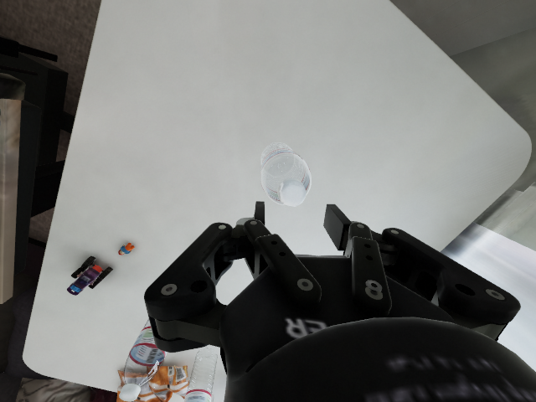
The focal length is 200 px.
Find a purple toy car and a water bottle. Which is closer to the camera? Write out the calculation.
Purple toy car: at (85, 275), depth ≈ 41.0 cm
Water bottle: at (208, 361), depth ≈ 54.1 cm
Depths: 41.0 < 54.1
Answer: purple toy car
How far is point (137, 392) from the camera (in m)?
0.321
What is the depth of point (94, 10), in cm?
84.8
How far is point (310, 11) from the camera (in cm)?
29.5
